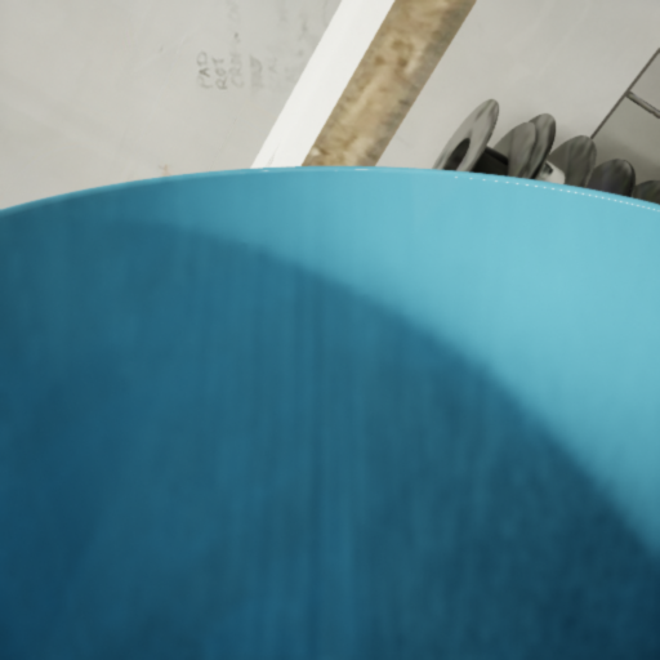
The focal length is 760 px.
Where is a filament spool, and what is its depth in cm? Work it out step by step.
Location: (575, 154)
Opposite edges: (535, 146), (593, 155)
Apparent size = √((593 − 535)² + (155 − 146)²) = 59 px
Physical size ≈ 7.9 cm
Depth = focal length × physical size / apparent size = 760 × 7.9 / 59 = 101.8 cm
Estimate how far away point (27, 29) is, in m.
1.215
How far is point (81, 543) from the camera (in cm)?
8.5
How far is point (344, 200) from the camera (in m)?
0.091
